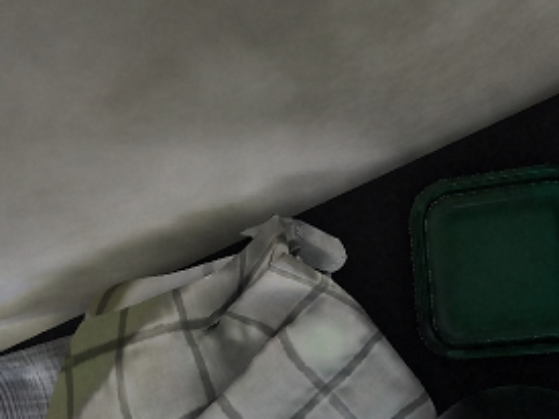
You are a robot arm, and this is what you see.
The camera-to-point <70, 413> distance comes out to 24.5 cm.
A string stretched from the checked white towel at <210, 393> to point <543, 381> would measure 16.2 cm.
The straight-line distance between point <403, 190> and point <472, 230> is 4.3 cm.
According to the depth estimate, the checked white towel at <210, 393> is 23.6 cm from the camera.
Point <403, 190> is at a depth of 26.0 cm.
